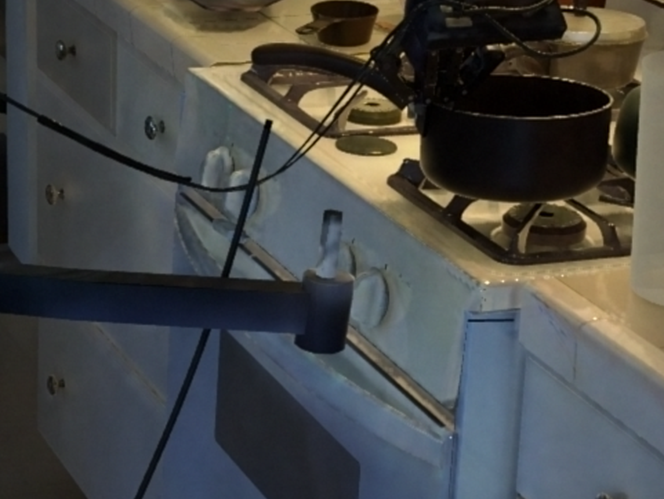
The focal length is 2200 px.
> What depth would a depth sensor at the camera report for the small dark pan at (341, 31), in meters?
Around 2.68 m.
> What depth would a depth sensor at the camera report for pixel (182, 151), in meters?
Around 2.57 m.
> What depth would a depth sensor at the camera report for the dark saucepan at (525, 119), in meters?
Around 2.02 m.
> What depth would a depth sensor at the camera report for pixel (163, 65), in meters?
Around 2.75 m.
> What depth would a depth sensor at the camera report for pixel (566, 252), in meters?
Around 2.02 m.
